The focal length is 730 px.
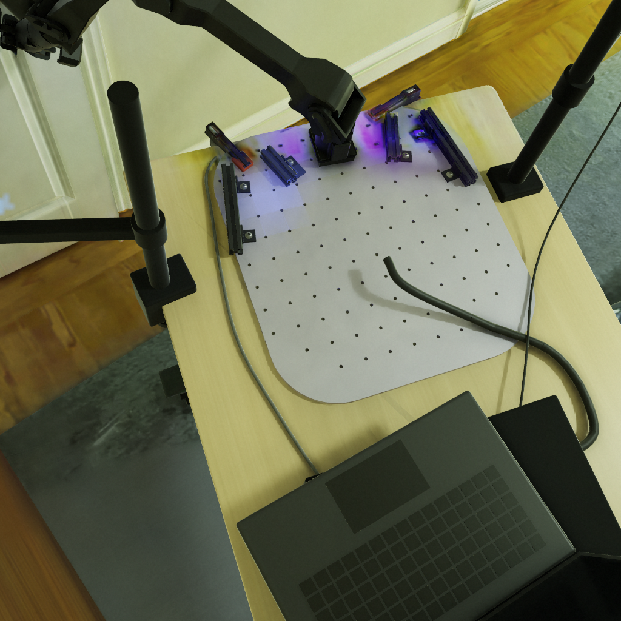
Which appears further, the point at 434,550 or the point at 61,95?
the point at 61,95

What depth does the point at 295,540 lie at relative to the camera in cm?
84.8

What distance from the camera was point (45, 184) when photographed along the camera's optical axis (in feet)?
5.952

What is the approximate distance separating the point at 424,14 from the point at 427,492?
1.895 metres

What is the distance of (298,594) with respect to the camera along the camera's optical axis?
82.6 centimetres

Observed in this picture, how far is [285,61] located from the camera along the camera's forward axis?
3.410ft

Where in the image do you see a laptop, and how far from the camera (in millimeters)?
[392, 536], 860 millimeters

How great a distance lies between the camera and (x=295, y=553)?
0.842 metres

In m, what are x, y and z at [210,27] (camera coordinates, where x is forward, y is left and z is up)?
(1.029, 0.141, 0.398)

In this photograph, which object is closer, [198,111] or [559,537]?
[559,537]

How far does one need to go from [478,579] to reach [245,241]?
56.9cm

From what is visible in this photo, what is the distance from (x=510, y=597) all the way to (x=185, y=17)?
863 millimetres

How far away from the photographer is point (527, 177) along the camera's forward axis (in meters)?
1.187

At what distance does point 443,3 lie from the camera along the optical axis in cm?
237.3

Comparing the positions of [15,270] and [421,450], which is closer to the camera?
[421,450]

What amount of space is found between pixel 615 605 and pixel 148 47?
150.5 centimetres

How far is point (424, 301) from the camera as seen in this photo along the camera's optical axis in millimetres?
1061

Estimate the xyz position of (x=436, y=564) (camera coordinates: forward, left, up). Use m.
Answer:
(0.852, -0.147, -0.296)
